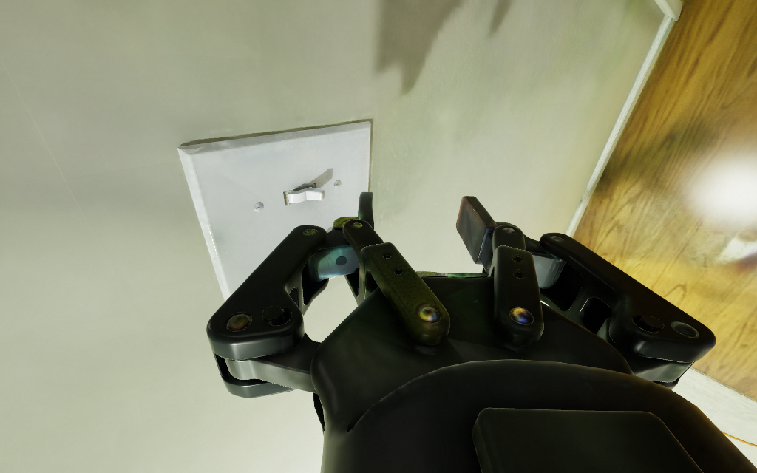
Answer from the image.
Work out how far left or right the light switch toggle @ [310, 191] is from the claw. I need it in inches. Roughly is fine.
3 inches to the left.
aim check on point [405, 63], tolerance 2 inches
No.
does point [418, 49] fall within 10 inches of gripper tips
Yes.
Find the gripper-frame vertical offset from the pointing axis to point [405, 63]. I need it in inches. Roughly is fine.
3 inches up.
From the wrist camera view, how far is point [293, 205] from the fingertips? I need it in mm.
84 millimetres.
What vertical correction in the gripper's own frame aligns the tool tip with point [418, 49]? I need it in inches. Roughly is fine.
3 inches up.
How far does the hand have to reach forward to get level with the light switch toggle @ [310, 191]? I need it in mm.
28 millimetres.
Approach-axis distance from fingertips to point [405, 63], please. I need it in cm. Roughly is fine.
10 centimetres.
